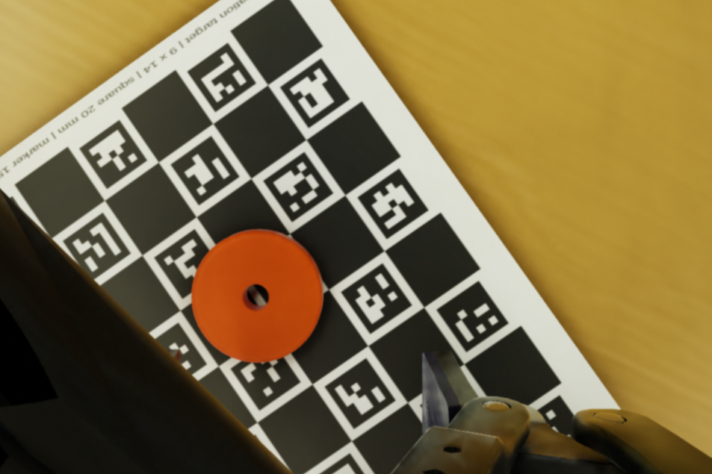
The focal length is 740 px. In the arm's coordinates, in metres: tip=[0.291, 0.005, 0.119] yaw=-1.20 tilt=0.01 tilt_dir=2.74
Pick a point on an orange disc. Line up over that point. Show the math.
Orange disc: at (225, 330)
Where the gripper would land: (308, 345)
Offset right in the image ≈ -0.023 m
Offset up in the image ≈ 0.006 m
Image right, in the arm's axes = (cos(yaw), sin(yaw)) = (cos(-1.20), sin(-1.20)) = (0.362, -0.932)
Image up, in the arm's axes = (-sin(yaw), cos(yaw)) = (0.932, 0.362)
Move = offset right × image right + offset up × image up = -0.023 × (0.362, -0.932) + 0.006 × (0.932, 0.362) = (-0.003, 0.024) m
Goal = tip + move = (0.291, 0.005) + (-0.003, 0.024) = (0.288, 0.029) m
Length of the move = √((-0.003)² + 0.024²) = 0.024 m
Already lined up (within 0.02 m)? 0.024 ≥ 0.02, so no
